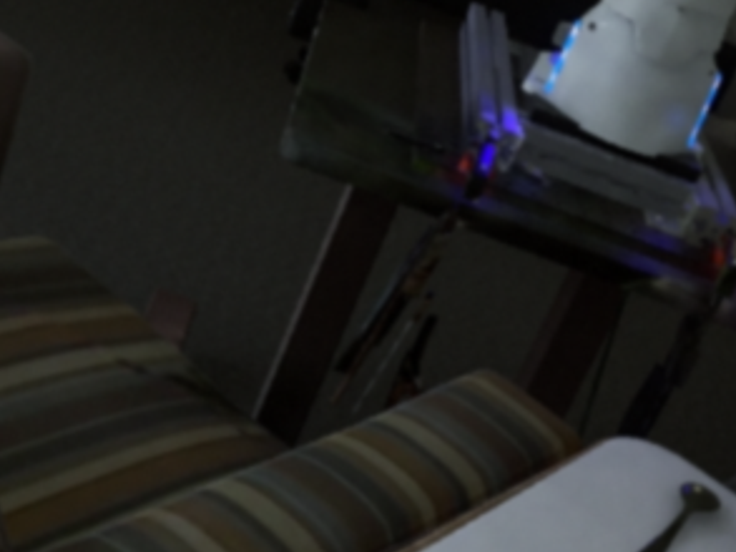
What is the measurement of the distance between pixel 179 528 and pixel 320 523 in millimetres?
107

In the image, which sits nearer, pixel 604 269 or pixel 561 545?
pixel 561 545

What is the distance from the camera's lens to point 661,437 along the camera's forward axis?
2.763m

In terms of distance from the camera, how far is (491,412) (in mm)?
1232

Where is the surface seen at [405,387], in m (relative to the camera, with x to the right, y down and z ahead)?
(0.035, 0.103, 1.404)

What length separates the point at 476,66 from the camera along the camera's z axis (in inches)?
59.96

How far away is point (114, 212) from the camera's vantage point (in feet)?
8.935

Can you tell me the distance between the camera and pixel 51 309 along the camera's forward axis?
4.850 feet

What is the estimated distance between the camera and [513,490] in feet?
3.652

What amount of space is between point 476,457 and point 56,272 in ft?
1.921

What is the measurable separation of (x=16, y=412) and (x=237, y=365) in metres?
1.123

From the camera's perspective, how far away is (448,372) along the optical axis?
8.761 ft

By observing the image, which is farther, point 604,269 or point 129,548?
point 604,269

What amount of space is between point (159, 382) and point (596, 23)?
536 millimetres

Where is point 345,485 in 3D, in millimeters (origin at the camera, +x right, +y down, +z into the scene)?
(-16, 145, 1047)

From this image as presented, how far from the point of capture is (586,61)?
1424 mm
